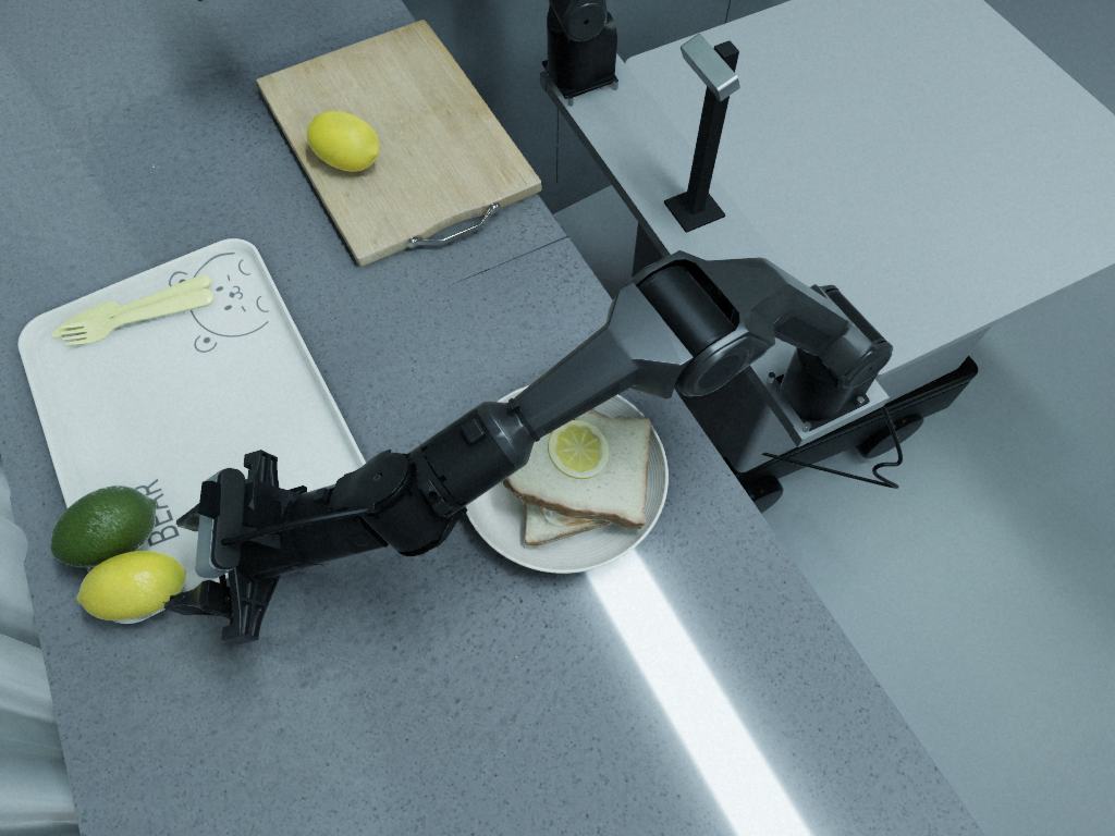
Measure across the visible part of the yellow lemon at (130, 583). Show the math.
Physical size ≈ 5.6 cm
Edges: (123, 554), (139, 616)
Size in the image = √((139 − 123)² + (616 − 554)²) = 64 px
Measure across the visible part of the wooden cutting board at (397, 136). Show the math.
Physical size ≈ 23.8 cm
Edges: (313, 185), (477, 92)
Size in the image = √((477 − 313)² + (185 − 92)²) = 189 px
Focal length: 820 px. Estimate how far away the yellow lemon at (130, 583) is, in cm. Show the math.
Depth = focal length × physical size ÷ size in the image = 820 × 5.6 ÷ 64 = 71.8 cm
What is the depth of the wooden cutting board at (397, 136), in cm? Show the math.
Depth = focal length × physical size ÷ size in the image = 820 × 23.8 ÷ 189 = 103.3 cm
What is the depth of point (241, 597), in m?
0.628
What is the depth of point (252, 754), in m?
0.684
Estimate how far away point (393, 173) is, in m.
0.959
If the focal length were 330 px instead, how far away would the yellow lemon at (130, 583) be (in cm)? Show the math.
Depth = focal length × physical size ÷ size in the image = 330 × 5.6 ÷ 64 = 28.9 cm
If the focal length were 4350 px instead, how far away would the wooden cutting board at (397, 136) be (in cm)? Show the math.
Depth = focal length × physical size ÷ size in the image = 4350 × 23.8 ÷ 189 = 547.8 cm
